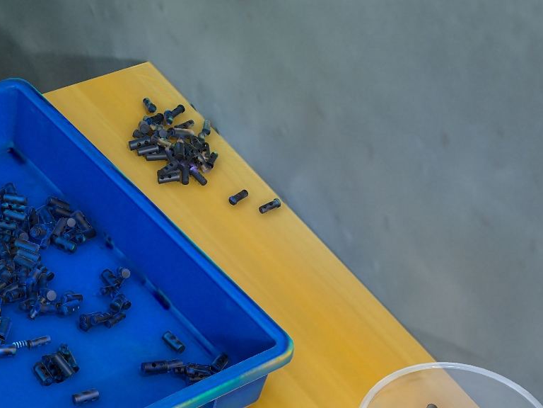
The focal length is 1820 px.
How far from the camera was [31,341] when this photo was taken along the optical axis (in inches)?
52.52

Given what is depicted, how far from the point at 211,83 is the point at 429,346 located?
0.316m

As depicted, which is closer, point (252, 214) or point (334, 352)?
point (334, 352)

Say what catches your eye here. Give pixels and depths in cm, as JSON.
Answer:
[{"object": "dark grey sleeve", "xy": [85, 394], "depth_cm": 129.9}]

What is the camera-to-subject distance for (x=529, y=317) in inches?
49.66

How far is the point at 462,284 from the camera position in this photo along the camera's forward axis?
1.319m

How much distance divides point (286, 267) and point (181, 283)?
0.364 ft

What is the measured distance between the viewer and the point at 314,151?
1.436 metres

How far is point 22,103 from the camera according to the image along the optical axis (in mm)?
1479

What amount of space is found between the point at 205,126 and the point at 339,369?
0.290 metres

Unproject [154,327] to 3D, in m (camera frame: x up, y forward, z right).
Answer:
(-0.093, 1.370, -0.088)

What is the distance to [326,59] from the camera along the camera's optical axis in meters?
1.381

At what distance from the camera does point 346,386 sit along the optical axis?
134.9 cm

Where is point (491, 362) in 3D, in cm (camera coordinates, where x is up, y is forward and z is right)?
(-11.4, 131.7, 15.9)

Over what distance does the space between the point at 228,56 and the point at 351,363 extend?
0.293m

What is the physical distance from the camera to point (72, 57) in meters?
1.762

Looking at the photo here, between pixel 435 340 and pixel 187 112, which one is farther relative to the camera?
pixel 187 112

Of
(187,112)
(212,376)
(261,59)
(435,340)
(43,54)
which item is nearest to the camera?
(212,376)
